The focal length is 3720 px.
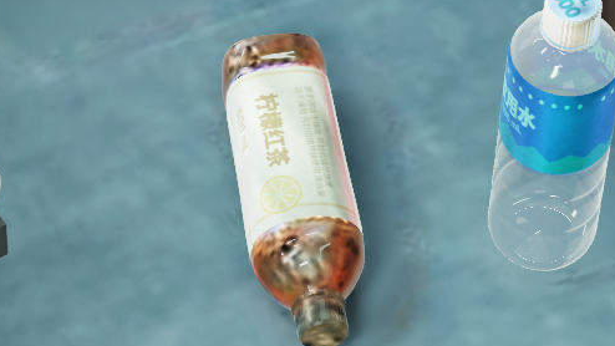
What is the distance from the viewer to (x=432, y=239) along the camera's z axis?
2125 millimetres

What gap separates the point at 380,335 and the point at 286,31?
22.4 centimetres

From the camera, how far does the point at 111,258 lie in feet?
6.921

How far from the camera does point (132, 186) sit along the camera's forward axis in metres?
2.141

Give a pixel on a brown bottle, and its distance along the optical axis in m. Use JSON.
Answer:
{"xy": [258, 95], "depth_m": 2.108}

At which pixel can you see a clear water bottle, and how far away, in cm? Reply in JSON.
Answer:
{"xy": [557, 197], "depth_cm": 204.8}

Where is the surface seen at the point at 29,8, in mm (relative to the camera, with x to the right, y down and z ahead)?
(-166, -99, 2218)

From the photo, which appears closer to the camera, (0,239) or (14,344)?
(0,239)

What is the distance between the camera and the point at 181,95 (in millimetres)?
2182

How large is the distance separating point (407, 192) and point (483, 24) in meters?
0.135

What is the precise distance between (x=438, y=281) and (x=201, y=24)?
230 millimetres

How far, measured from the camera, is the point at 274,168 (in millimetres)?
2078

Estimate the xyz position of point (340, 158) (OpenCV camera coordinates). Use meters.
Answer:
(0.019, -0.008, 2.093)

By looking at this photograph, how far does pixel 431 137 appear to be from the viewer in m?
2.169

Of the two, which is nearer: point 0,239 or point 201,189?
point 0,239

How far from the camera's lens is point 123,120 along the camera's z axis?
216.9 centimetres

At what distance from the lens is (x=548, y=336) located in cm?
208.7

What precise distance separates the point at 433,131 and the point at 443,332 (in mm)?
142
